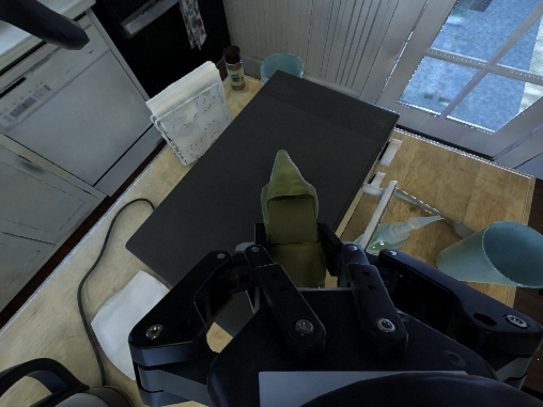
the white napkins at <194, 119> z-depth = 0.45 m
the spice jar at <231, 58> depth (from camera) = 0.54 m
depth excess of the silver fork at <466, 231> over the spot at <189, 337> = 0.39 m
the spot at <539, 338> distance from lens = 0.08 m
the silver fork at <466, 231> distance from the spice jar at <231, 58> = 0.64 m
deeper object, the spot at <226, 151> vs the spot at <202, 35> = the spot at <202, 35>
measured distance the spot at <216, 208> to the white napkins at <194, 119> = 0.27 m
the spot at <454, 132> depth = 1.53 m
